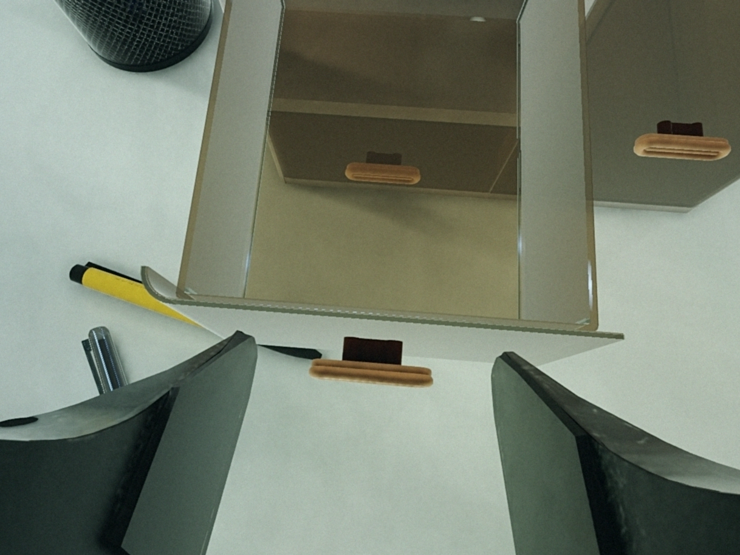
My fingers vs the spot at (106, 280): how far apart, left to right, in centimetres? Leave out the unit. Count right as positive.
-13.7

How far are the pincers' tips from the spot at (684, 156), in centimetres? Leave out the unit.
14.9

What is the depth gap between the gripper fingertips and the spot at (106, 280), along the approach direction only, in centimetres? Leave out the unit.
7.6

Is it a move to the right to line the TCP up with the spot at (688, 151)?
Yes

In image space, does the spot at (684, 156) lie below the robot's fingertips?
No

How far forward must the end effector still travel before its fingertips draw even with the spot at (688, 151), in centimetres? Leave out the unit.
9.1

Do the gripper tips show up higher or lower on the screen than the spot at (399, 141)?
Lower

